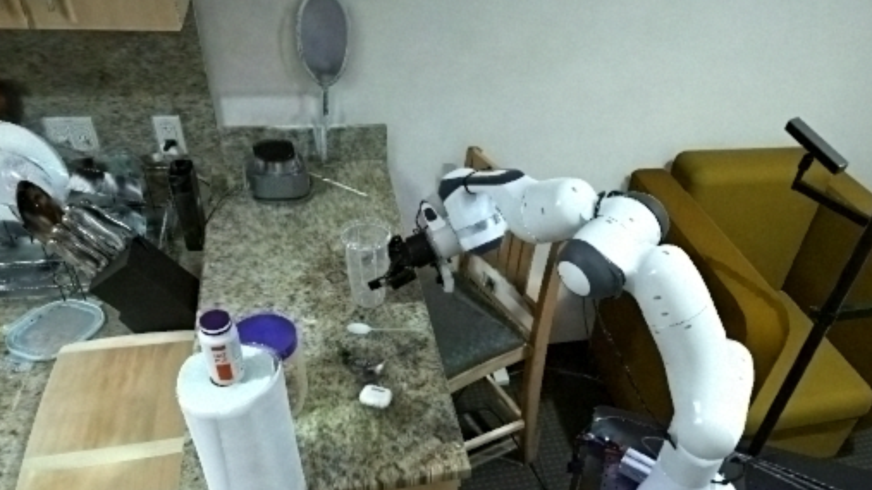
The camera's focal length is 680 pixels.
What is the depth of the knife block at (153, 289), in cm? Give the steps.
Physical size ≈ 17.8 cm
Edges: (125, 326), (175, 262)
Size in the image = √((175 − 125)² + (326 − 262)²) = 81 px
Distance = focal length × physical size ÷ size in the image = 680 × 17.8 ÷ 81 = 149.4 cm
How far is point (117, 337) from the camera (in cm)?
150.1
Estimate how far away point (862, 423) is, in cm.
237.0
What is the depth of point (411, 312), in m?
1.537
